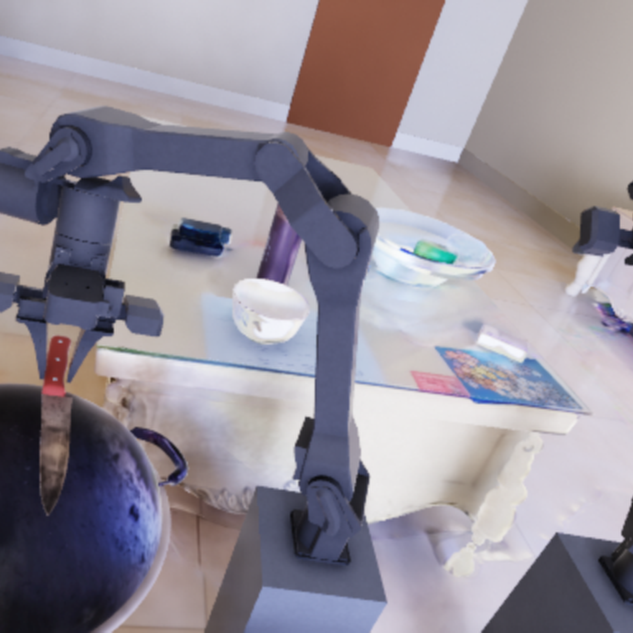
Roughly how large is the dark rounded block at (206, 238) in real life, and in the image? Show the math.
True size ≈ 12.5 cm
Opposite edges: (169, 231), (230, 243)
Size in pixels = √((230 − 169)² + (243 − 231)²) = 62 px
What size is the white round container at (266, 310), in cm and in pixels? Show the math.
True size ≈ 12.7 cm
Opposite edges: (232, 311), (309, 311)
Size in pixels = 309 − 232 = 77 px
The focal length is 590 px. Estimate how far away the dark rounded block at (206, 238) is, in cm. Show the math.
Distance from the camera = focal length × true size / size in pixels = 590 × 12.5 / 62 = 119.0 cm
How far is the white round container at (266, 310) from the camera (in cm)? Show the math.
Distance from the camera = focal length × true size / size in pixels = 590 × 12.7 / 77 = 97.3 cm
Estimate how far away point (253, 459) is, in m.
1.060
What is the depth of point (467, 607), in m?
1.204
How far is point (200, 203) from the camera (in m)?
1.442
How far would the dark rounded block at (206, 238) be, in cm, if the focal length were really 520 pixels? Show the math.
Distance from the camera = focal length × true size / size in pixels = 520 × 12.5 / 62 = 104.8 cm
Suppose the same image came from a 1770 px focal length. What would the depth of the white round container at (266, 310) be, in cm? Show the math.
Distance from the camera = focal length × true size / size in pixels = 1770 × 12.7 / 77 = 291.9 cm
